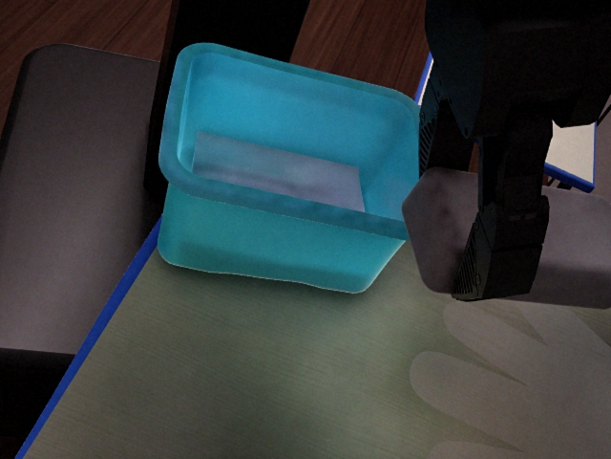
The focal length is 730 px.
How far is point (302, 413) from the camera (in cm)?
49.7
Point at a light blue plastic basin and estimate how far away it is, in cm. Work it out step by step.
Position in the image: (294, 106)
Endpoints: (270, 279), (304, 67)
Apparent span = √((304 - 270)² + (279 - 67)²) = 215 px
True span ≈ 16.2 cm
Depth = focal length · true span / apparent span = 730 · 16.2 / 215 = 55.0 cm
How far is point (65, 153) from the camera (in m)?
1.100
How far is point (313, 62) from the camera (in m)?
1.951
